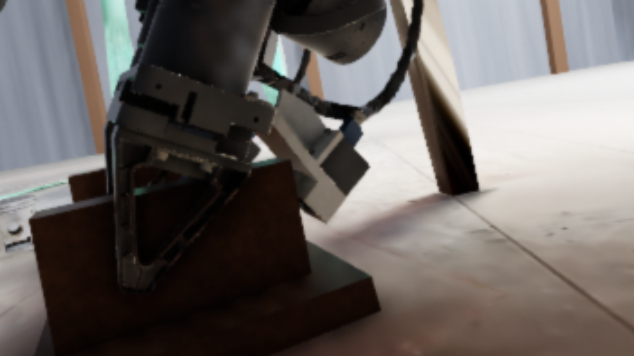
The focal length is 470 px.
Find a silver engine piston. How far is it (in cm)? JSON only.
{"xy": [22, 210], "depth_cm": 51.2}
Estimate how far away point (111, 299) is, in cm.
22.1
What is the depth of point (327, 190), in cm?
27.2
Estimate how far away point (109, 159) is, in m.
0.253
